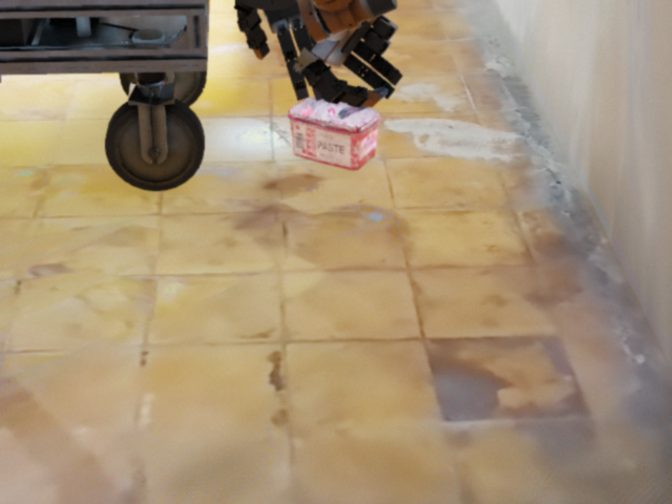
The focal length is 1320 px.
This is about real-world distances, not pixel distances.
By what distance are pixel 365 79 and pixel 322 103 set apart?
0.124 metres

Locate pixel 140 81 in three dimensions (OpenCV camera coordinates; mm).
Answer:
(-330, -287, 2223)

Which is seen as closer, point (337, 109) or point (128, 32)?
point (128, 32)

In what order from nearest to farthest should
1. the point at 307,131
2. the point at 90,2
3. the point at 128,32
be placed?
the point at 90,2 → the point at 128,32 → the point at 307,131

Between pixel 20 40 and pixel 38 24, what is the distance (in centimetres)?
11.1

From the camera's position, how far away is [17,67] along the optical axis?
6.909 feet

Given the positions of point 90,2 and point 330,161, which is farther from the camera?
point 330,161

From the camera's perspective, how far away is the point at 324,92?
2.289 meters

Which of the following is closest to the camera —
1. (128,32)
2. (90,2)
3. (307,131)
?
(90,2)

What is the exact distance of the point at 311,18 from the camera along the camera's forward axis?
2044 mm

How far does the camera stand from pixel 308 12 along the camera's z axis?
2.044 m

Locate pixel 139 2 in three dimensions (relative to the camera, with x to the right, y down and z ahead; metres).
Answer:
(-0.308, -0.390, 2.067)

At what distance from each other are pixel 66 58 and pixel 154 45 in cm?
14.2

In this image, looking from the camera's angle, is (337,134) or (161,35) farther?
(337,134)

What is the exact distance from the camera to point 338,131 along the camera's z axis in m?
2.374

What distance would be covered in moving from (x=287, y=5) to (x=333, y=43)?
1.398ft

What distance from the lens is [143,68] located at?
6.962ft

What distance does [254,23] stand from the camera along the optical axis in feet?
8.359

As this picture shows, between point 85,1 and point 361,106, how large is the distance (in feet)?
1.795

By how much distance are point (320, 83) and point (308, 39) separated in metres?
0.185

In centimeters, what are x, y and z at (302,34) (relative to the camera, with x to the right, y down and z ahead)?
(-6.1, -40.2, 243.8)

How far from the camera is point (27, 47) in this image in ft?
6.925

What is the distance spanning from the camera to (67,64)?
83.04 inches
